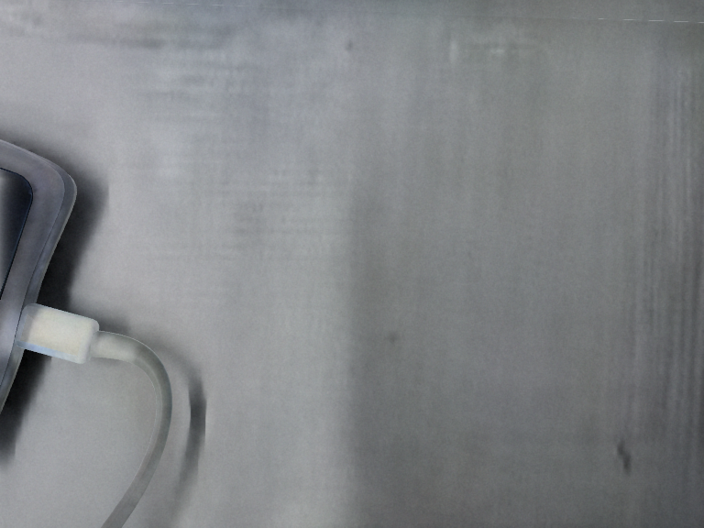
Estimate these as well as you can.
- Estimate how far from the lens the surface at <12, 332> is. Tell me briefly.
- Around 16.4 centimetres.
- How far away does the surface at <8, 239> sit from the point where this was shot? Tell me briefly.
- Roughly 16.0 centimetres.
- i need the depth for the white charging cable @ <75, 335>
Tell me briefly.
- Around 16.4 centimetres.
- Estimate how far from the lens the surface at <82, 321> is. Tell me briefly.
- Roughly 16.5 centimetres from the viewpoint.
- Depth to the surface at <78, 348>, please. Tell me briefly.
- Somewhere near 16.5 centimetres.
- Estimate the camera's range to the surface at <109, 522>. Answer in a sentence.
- It's roughly 15.5 centimetres from the lens.
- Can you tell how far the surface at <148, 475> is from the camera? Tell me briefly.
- Looks like 16.1 centimetres.
